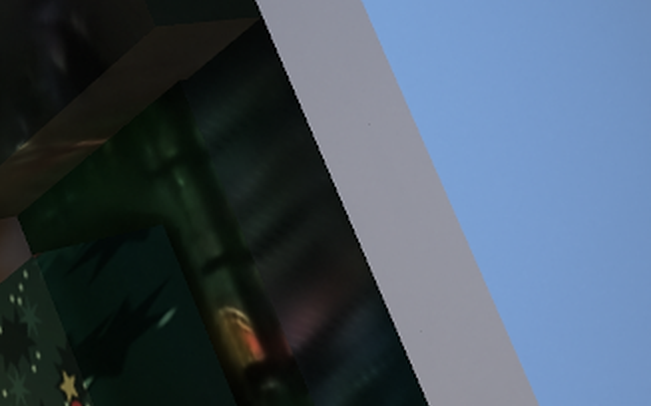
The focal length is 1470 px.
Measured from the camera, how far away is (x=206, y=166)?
2.223ft

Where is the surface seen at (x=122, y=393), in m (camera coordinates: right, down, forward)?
(-0.087, 0.081, 0.626)

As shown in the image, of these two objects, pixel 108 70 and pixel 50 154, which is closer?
pixel 108 70

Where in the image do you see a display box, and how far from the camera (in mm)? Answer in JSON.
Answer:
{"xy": [52, 357], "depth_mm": 626}

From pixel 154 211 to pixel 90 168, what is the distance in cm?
4.8

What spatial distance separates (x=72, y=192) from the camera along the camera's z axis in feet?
2.434

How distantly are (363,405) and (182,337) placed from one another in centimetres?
9.0

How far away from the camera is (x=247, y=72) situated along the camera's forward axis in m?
0.714

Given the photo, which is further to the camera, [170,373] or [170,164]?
[170,164]

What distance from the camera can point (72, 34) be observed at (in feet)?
2.075

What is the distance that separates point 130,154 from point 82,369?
0.131 m

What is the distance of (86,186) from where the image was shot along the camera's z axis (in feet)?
2.409

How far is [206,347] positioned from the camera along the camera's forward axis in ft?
2.193

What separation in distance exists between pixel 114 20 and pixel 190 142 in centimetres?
8.7

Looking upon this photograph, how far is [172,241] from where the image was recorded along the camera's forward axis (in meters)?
0.700

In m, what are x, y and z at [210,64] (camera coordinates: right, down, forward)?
(-0.055, -0.066, 0.698)

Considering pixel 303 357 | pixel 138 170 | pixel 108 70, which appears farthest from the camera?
pixel 138 170

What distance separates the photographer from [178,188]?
2.270ft
